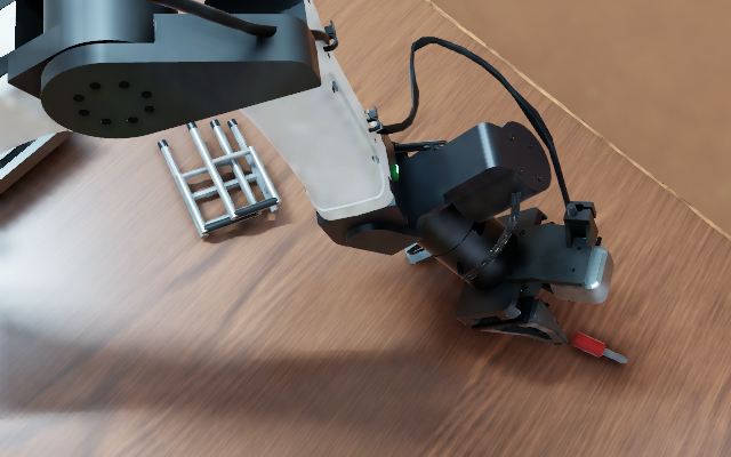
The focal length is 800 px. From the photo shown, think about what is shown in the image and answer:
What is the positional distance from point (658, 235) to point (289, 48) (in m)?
0.569

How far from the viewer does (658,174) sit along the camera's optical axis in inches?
32.75

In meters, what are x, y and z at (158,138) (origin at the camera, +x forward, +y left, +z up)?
(0.729, 0.190, 0.082)

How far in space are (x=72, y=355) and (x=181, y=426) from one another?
103mm

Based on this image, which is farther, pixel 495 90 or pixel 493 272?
pixel 495 90

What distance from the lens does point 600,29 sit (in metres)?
0.754

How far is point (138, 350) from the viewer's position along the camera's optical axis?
646mm

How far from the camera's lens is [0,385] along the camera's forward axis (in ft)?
2.004

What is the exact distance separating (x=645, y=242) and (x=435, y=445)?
1.020 ft

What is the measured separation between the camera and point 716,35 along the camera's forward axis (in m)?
0.684

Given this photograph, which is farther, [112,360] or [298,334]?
[298,334]

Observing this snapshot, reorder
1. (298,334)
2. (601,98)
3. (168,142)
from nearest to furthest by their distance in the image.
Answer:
(298,334) < (168,142) < (601,98)

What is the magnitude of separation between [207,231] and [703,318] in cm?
48.5

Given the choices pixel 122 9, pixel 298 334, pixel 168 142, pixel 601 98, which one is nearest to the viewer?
pixel 122 9

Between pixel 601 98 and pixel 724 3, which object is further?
pixel 601 98

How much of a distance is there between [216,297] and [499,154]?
277mm

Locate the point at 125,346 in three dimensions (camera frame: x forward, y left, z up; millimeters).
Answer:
(644, 195, -96)

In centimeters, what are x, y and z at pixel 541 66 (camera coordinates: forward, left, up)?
(83.3, -18.5, 16.9)

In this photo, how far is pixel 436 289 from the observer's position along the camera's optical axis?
2.392ft

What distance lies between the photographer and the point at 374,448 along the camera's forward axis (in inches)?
25.81

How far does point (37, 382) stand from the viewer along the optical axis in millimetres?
618

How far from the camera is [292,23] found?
1.199 ft

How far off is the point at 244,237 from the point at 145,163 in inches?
4.42
